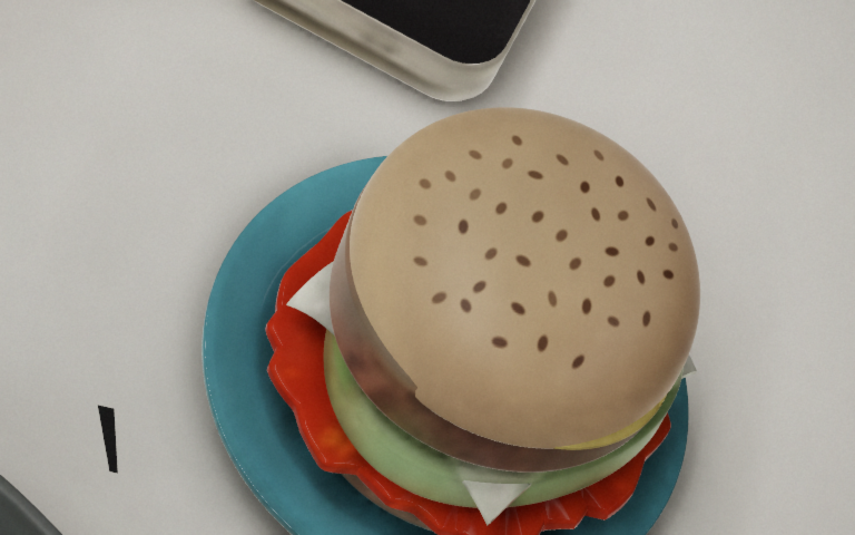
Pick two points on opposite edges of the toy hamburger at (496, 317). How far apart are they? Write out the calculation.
Actual size ≈ 8.0 cm
Edge pixels: (385, 510), (603, 134)
Apparent size = √((603 - 385)² + (510 - 134)²) = 435 px
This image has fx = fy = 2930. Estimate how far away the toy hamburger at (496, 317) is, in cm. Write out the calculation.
Distance from the camera = focal length · actual size / apparent size = 2930 · 8.0 / 435 = 53.9 cm
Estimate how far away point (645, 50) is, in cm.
63.5
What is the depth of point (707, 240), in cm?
61.6
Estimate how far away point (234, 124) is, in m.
0.597
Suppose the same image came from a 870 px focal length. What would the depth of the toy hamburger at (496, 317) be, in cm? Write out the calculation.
Distance from the camera = focal length · actual size / apparent size = 870 · 8.0 / 435 = 16.0 cm
